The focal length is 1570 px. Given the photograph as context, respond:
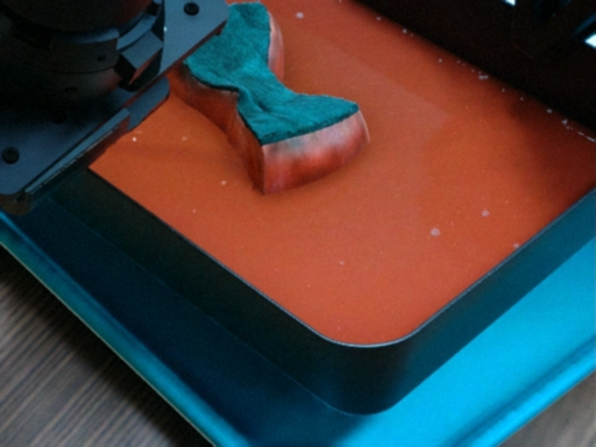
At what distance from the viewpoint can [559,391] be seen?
0.57 m

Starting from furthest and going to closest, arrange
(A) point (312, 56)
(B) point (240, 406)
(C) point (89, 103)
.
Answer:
(A) point (312, 56) → (B) point (240, 406) → (C) point (89, 103)

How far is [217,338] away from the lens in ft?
1.99

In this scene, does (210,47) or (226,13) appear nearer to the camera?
(226,13)

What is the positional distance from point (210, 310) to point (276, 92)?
11.0 centimetres

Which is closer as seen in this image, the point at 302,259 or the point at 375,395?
the point at 375,395

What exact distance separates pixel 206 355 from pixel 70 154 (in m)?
0.13

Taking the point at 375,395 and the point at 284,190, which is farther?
the point at 284,190

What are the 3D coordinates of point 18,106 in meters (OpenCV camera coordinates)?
(-0.087, -0.036, 0.490)

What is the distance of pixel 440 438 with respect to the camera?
1.885 ft

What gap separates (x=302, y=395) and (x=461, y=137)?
0.12 meters

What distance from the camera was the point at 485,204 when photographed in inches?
23.71

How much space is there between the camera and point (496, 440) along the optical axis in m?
0.56

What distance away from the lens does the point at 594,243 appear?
64.6 cm

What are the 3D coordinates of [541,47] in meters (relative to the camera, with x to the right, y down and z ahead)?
(0.096, -0.070, 0.620)

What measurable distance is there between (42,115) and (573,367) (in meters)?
0.22

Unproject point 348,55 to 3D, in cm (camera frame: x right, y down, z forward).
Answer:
(2.2, -7.2, 67.0)

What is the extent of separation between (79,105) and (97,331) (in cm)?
12.3

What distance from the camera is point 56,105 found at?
48.8 cm

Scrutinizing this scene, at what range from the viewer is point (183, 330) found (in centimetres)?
60.8

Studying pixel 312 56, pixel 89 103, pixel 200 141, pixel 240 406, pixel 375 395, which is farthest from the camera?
pixel 312 56

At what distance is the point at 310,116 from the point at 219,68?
0.173ft

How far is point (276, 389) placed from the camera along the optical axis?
1.931ft
